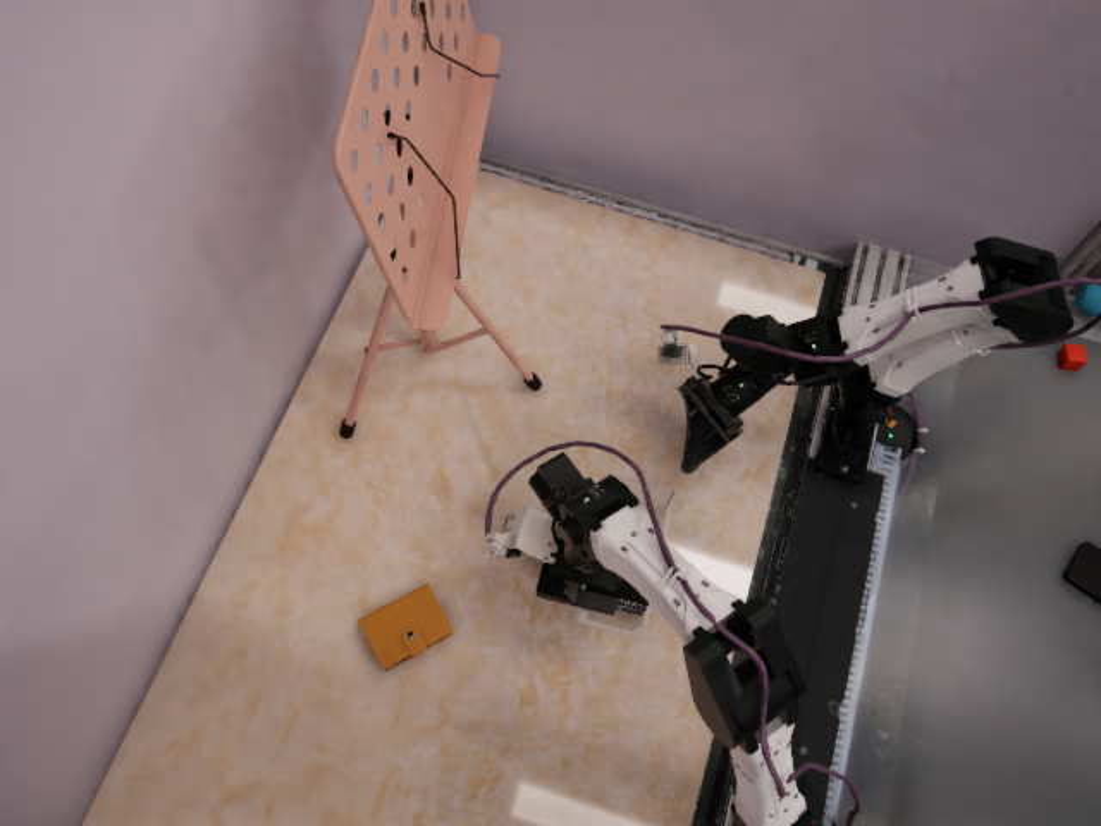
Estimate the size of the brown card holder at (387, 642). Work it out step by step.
Real span ≈ 10.2 cm
Opposite edges: (371, 646), (442, 609)
Span in the image = sqrt((442 - 371)^2 + (646 - 609)^2) = 80 px
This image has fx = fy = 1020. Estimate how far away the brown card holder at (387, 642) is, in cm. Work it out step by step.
Distance = focal length * real span / span in the image = 1020 * 10.2 / 80 = 130.1 cm
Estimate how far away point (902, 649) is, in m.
1.367
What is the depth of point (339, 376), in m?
1.500
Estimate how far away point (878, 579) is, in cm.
140.8
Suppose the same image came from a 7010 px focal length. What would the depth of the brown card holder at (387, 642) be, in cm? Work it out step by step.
Distance = focal length * real span / span in the image = 7010 * 10.2 / 80 = 893.8 cm
